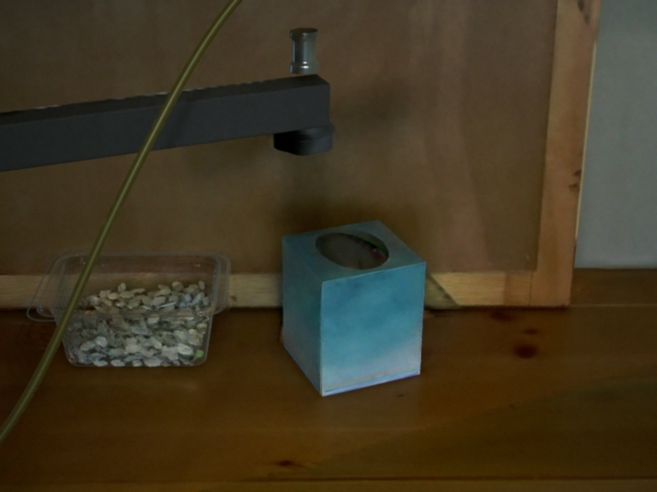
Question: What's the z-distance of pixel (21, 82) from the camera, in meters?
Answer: I'd say 1.19 m.

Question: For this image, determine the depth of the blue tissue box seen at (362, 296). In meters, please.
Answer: It's about 1.11 m away.

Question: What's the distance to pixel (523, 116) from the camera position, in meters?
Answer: Roughly 1.22 m from the viewpoint.

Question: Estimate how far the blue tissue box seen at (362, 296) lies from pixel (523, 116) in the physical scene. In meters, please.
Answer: About 0.28 m apart.

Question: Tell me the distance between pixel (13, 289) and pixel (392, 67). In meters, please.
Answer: It comes to 0.49 m.

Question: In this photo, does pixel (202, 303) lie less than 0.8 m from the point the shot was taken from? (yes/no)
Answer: no

